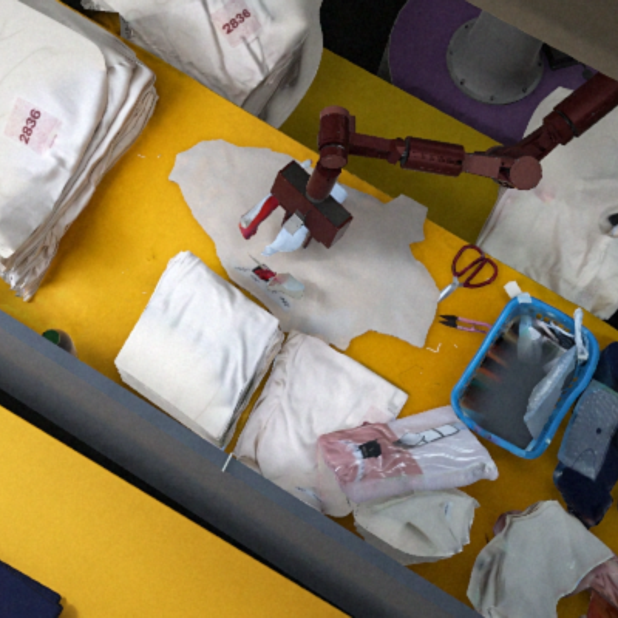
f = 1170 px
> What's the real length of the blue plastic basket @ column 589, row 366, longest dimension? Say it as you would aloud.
one foot
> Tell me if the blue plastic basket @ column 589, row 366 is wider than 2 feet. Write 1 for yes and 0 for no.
0
